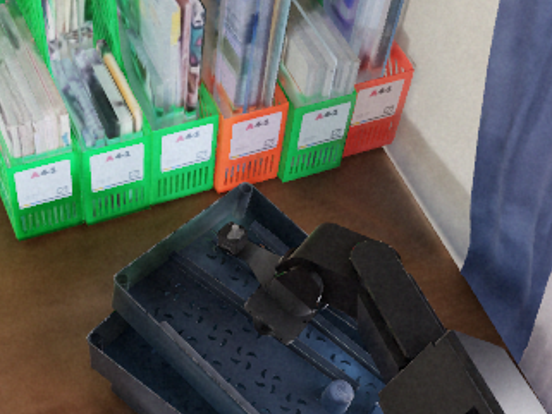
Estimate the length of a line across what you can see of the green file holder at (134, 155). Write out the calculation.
Physical size ≈ 9.7 cm
Edge pixels: (81, 174), (151, 163)
Size in the image = √((151 - 81)² + (174 - 163)²) = 71 px
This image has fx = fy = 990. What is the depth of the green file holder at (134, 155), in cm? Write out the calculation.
Distance = focal length × physical size / size in the image = 990 × 9.7 / 71 = 135.3 cm
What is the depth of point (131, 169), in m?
1.312
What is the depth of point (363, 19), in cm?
134.4
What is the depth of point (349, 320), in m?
1.182
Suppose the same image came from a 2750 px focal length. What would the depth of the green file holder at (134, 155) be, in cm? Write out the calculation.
Distance = focal length × physical size / size in the image = 2750 × 9.7 / 71 = 375.7 cm
